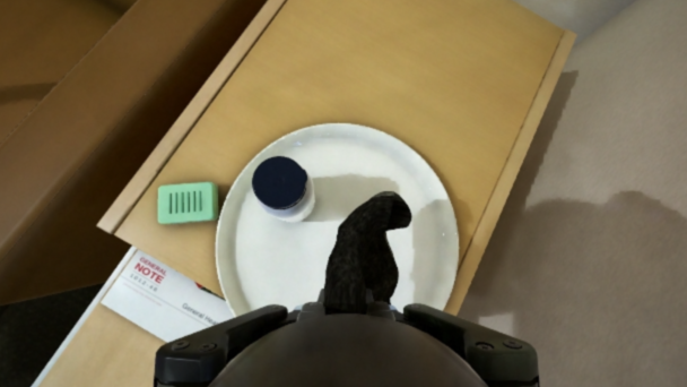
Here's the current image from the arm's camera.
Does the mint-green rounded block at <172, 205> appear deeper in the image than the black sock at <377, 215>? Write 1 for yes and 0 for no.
1

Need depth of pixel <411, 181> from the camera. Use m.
The depth is 0.316 metres.

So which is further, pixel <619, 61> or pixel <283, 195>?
Pixel <619, 61> is further.

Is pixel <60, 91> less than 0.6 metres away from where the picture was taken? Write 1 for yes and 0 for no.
1

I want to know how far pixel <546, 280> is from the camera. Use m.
Somewhere near 0.332 metres.

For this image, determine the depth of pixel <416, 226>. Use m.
0.308 metres.

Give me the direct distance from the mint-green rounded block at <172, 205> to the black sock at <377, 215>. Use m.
Close to 0.228 metres.

